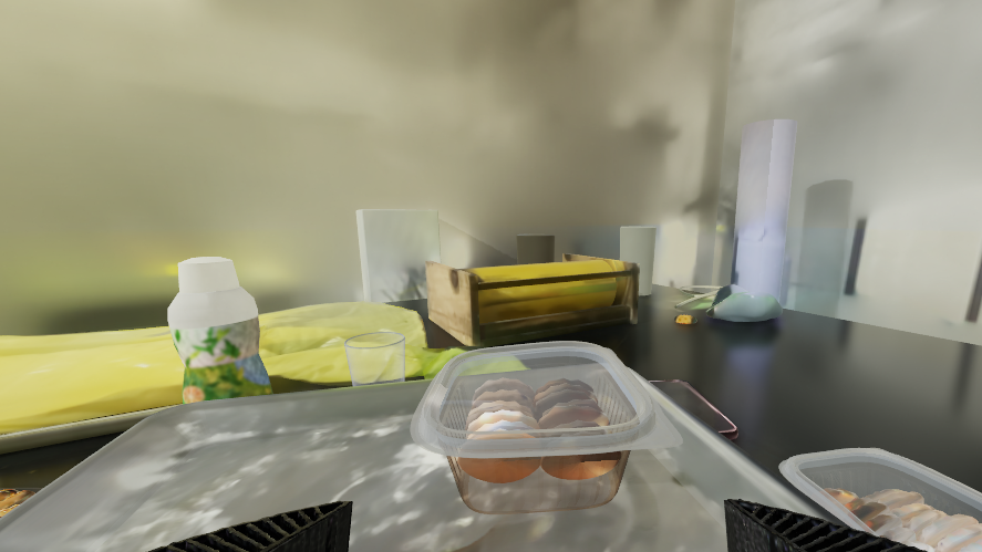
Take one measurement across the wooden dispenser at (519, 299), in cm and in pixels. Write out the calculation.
True size ≈ 48.6 cm
Edges: (427, 305), (638, 293)
Size in the image = √((638 − 427)² + (305 − 293)²) = 211 px
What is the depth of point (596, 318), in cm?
95.4
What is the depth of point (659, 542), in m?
0.190
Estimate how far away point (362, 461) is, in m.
0.255
